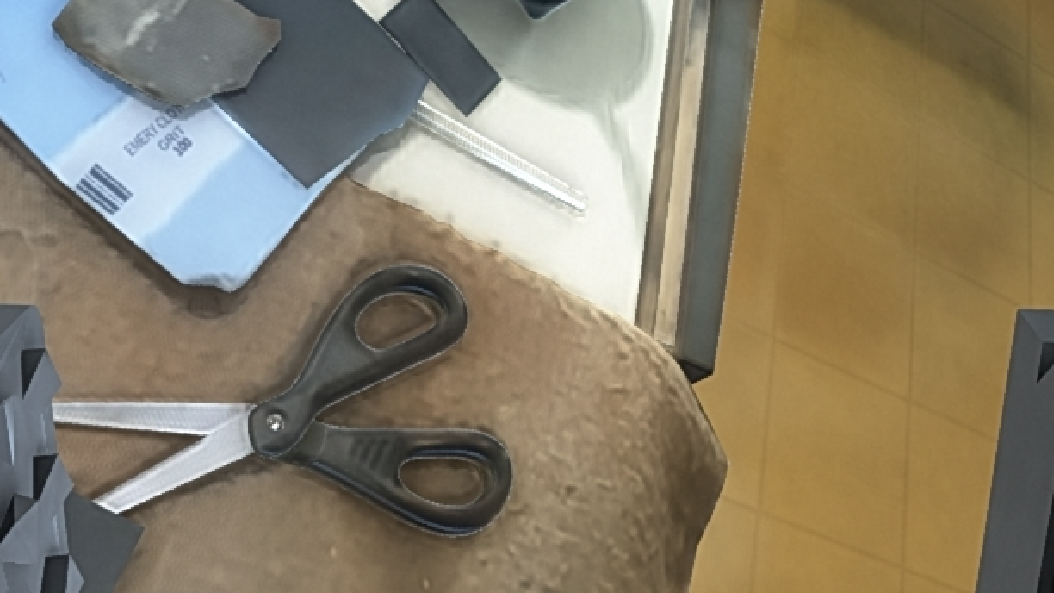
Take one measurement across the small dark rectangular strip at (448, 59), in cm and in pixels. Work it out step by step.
True span ≈ 5.0 cm
Edge pixels: (398, 2), (483, 98)
Span in pixels = √((483 − 398)² + (98 − 2)²) = 128 px
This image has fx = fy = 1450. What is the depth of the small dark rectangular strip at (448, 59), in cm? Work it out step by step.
Depth = focal length × true span / span in pixels = 1450 × 5.0 / 128 = 56.6 cm
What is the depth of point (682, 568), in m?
0.559
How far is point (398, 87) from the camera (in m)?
0.544
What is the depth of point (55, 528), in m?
0.070
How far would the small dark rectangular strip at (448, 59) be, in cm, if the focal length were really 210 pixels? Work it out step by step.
Depth = focal length × true span / span in pixels = 210 × 5.0 / 128 = 8.2 cm
